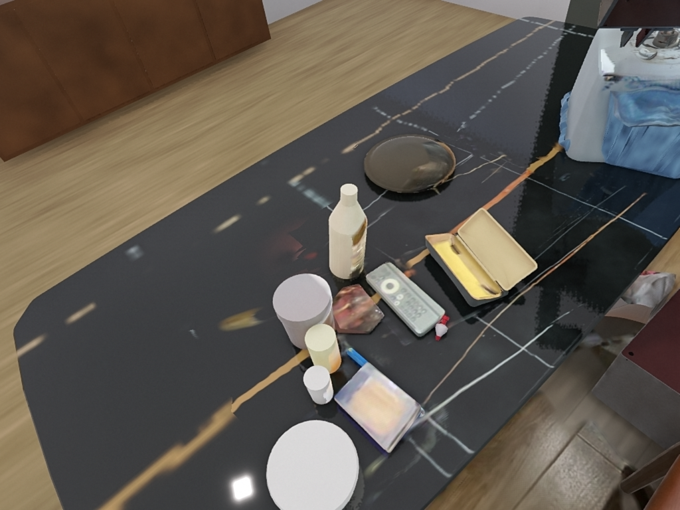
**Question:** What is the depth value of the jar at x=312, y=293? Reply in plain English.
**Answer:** Close to 67.5 cm.

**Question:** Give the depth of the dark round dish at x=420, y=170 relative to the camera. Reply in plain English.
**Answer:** 94.1 cm from the camera.

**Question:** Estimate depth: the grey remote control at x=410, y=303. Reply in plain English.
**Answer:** That's 74.2 cm.

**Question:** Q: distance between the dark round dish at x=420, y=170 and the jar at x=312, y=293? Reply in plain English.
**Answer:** The distance is about 42.1 cm.

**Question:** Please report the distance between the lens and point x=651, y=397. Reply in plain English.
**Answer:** 116.1 cm or so.

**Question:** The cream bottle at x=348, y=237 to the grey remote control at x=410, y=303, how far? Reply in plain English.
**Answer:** Looks like 15.5 cm.

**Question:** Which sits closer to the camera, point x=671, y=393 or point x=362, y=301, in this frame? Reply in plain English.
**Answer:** That would be point x=362, y=301.

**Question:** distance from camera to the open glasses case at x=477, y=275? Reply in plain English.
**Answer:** Depth: 77.5 cm.

